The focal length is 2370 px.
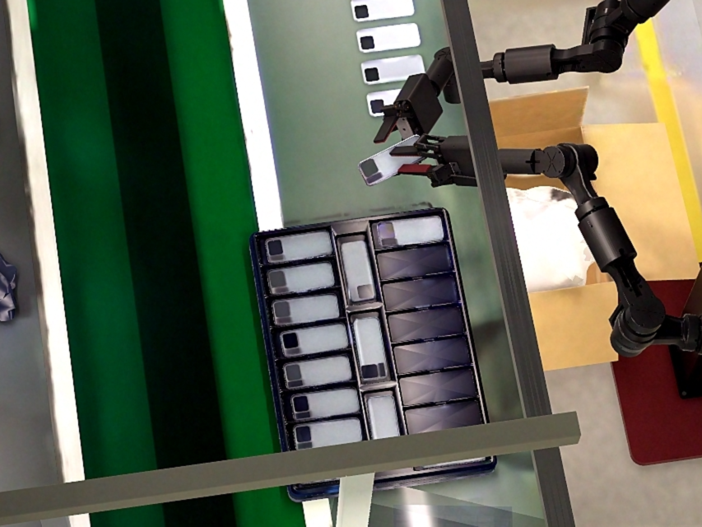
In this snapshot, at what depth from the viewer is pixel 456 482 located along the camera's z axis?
15.109 ft

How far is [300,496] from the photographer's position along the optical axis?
4.549 m

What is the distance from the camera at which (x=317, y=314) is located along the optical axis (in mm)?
4698

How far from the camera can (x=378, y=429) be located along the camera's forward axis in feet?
15.112

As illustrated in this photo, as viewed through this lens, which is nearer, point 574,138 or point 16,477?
point 16,477

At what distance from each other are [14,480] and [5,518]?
3.583ft

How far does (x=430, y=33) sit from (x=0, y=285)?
1.055m

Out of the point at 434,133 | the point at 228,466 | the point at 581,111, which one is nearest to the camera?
the point at 228,466

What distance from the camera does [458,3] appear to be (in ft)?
12.818

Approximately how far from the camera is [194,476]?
11.560ft

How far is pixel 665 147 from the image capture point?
5.410m

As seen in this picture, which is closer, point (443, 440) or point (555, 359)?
point (443, 440)

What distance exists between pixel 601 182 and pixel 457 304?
75.1 centimetres

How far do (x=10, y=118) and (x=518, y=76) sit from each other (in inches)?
41.39

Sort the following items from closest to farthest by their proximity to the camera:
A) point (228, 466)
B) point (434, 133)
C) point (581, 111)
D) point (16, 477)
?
point (228, 466), point (16, 477), point (434, 133), point (581, 111)

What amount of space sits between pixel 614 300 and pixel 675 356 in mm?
326

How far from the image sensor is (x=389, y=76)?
4950 millimetres

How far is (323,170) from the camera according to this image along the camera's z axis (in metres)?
4.865

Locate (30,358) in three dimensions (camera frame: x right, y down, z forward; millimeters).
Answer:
(-631, 187, 4679)

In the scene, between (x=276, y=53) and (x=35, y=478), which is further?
(x=276, y=53)

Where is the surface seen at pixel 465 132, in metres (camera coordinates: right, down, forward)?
(0.237, -0.272, 4.911)

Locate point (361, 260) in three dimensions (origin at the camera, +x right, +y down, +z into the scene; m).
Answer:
(0.021, -0.006, 4.742)

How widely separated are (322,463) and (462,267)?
4.302 feet
